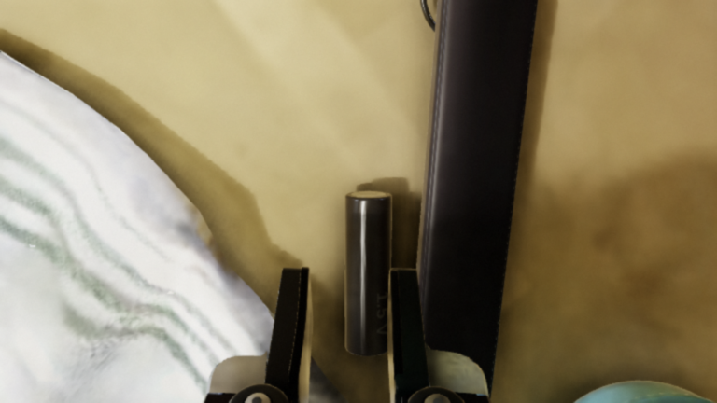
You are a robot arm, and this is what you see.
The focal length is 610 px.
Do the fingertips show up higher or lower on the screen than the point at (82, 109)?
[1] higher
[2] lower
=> 2
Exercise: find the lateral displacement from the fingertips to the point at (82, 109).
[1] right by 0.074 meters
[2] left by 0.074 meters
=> 2
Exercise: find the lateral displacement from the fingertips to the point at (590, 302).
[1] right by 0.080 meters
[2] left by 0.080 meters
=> 1
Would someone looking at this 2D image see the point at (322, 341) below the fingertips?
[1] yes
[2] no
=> 1
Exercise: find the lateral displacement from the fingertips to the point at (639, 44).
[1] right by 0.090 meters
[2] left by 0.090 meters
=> 1
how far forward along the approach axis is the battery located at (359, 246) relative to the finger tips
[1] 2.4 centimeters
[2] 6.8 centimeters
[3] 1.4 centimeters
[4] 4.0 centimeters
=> 1
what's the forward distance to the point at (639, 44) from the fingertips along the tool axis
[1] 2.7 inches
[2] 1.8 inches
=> 1
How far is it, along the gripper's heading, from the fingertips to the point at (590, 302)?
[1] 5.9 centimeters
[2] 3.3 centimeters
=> 2
